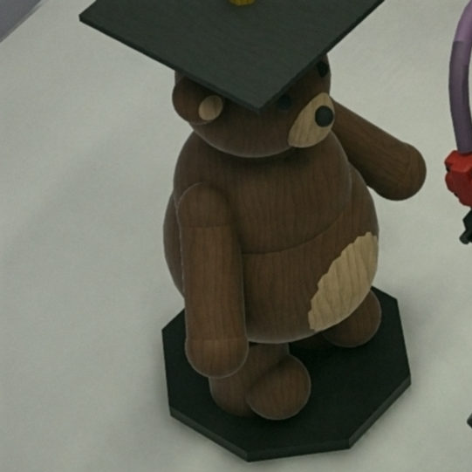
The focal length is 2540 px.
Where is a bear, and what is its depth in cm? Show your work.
Position in the image: (262, 273)
Opposite edges: (164, 250), (377, 264)
Size in the image = √((377 - 164)² + (264 - 250)²) = 213 px
Real size ≈ 10.3 cm
Depth = focal length · real size / size in the image = 2540 · 10.3 / 213 = 122.8 cm
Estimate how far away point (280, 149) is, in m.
1.159
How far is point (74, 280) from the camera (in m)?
1.365
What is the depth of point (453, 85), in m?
0.895
